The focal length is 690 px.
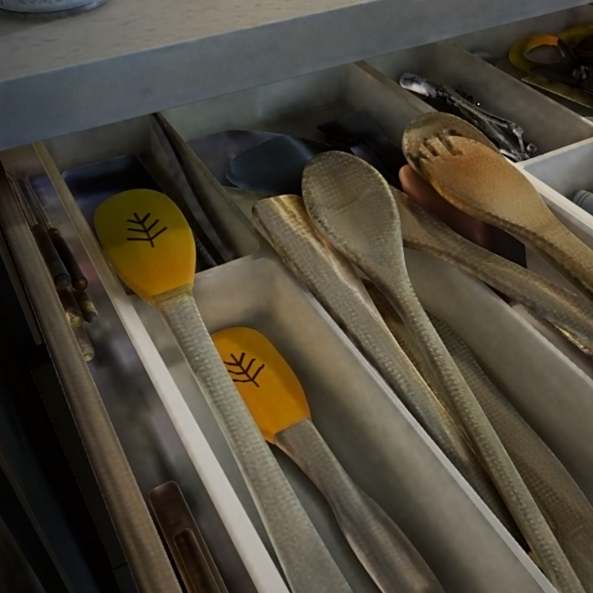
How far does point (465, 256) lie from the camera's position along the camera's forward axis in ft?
1.298

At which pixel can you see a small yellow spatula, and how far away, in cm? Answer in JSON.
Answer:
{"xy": [408, 575], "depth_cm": 30.1}

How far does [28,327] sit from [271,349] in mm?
196

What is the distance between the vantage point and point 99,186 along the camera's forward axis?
1.697ft

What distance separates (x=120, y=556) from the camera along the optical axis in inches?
26.85

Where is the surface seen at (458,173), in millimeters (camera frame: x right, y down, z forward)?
(100, -76, 425)

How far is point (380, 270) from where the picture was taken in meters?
0.389

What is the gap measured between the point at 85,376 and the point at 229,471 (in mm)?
100

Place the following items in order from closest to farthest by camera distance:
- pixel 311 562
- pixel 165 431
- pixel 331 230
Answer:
1. pixel 311 562
2. pixel 165 431
3. pixel 331 230

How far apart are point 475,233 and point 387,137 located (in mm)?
167

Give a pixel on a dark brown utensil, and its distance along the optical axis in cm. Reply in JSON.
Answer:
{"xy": [180, 537], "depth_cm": 30.3}

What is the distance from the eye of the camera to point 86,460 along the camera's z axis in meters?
0.570

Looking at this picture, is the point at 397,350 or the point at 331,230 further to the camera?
the point at 331,230

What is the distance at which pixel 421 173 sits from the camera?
0.440 metres

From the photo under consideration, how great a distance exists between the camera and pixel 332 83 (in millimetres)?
628

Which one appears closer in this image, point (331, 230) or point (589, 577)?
point (589, 577)

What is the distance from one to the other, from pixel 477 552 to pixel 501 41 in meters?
0.563

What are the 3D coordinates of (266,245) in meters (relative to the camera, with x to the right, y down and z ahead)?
(-0.018, -0.031, 0.415)

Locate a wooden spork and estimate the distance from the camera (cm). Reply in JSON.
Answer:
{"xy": [449, 170], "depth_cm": 42.6}

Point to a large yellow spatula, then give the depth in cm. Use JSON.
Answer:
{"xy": [166, 245], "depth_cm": 39.7}

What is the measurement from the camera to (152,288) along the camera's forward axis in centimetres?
37.5

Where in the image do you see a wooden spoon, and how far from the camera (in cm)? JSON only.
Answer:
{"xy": [374, 244], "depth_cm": 40.6}
